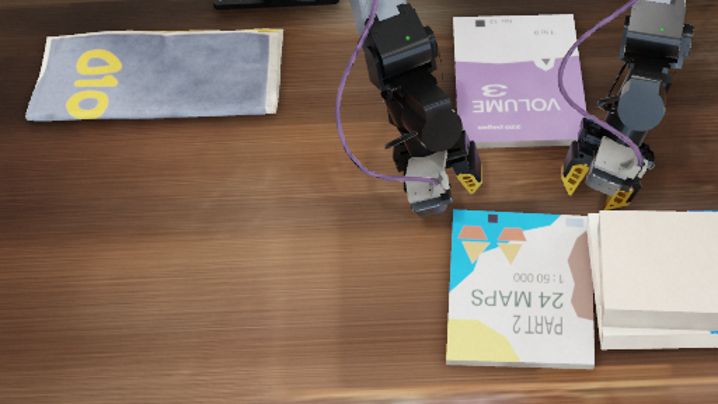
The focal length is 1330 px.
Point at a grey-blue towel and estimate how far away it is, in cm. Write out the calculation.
Location: (91, 80)
Opposite edges: (39, 76), (280, 71)
Apparent size = sqrt((280 - 39)^2 + (76 - 71)^2) = 241 px
Physical size: about 36.7 cm
Distance = focal length * physical size / apparent size = 1330 * 36.7 / 241 = 202.5 cm
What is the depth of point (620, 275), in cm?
162.2
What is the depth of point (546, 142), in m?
1.872
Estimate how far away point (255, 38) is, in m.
2.031
